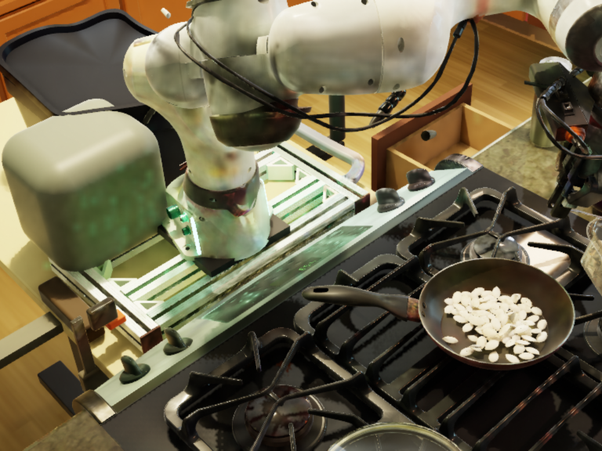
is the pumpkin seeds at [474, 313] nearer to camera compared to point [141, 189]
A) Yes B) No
A
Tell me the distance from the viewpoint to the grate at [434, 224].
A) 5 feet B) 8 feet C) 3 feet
A
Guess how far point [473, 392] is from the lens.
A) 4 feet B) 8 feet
A
